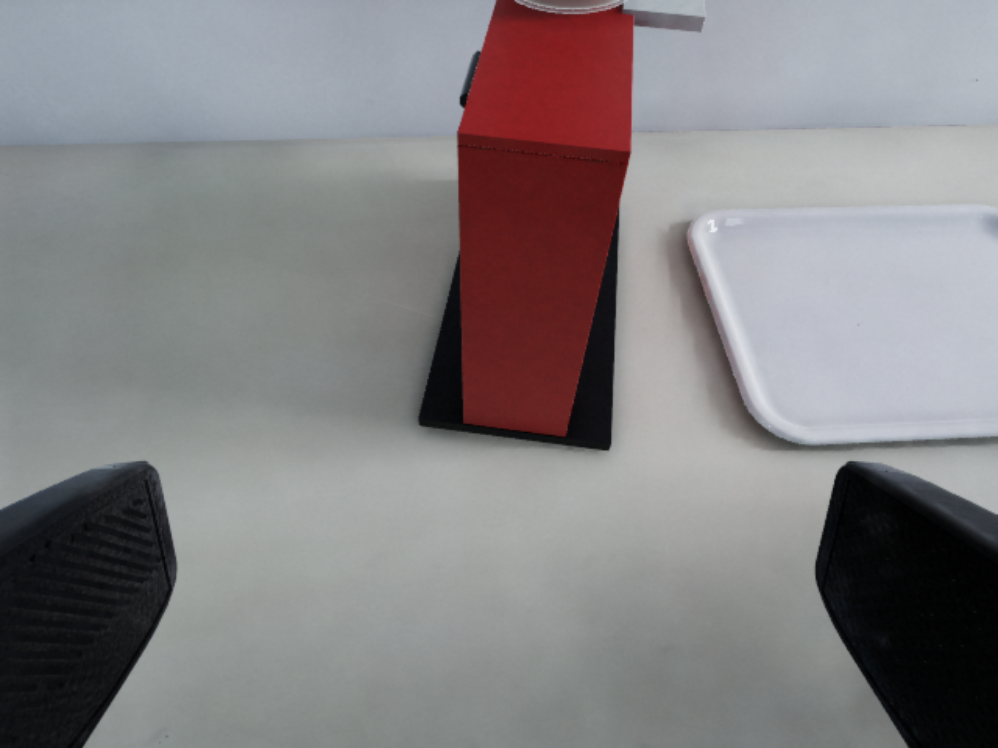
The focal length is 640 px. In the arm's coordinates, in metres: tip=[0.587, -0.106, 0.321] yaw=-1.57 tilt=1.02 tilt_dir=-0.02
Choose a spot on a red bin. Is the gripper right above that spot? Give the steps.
Red bin: at (515, 137)
Going straight down, the gripper lands at: (480, 730)
Offset right in the picture: about 0.007 m
Offset up in the picture: about 0.150 m
Picture right, in the arm's axes = (cos(yaw), sin(yaw)) = (cos(-1.57), sin(-1.57)) = (0.001, -1.000)
Picture up, in the arm's axes = (-sin(yaw), cos(yaw)) = (1.000, 0.001)
Move = offset right * picture right + offset up * picture up = 0.007 * (0.001, -1.000) + 0.150 * (1.000, 0.001) = (0.150, -0.007) m
Target = tip + move = (0.587, -0.106) + (0.150, -0.007) = (0.737, -0.113) m
Distance to move = sqrt(0.150^2 + (-0.007)^2) = 0.150 m
Lined up (within 0.02 m)? 0.150 >= 0.02, so no
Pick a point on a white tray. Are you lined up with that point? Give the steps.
White tray: at (877, 362)
Going straight down, the gripper lands at: (480, 730)
Offset right in the picture: about 0.248 m
Offset up in the picture: about 0.205 m
Picture right, in the arm's axes = (cos(yaw), sin(yaw)) = (cos(-1.57), sin(-1.57)) = (0.001, -1.000)
Picture up, in the arm's axes = (-sin(yaw), cos(yaw)) = (1.000, 0.001)
Move = offset right * picture right + offset up * picture up = 0.248 * (0.001, -1.000) + 0.205 * (1.000, 0.001) = (0.205, -0.248) m
Target = tip + move = (0.587, -0.106) + (0.205, -0.248) = (0.792, -0.354) m
Distance to move = sqrt(0.205^2 + (-0.248)^2) = 0.322 m
Lined up (within 0.02 m)? 0.322 >= 0.02, so no
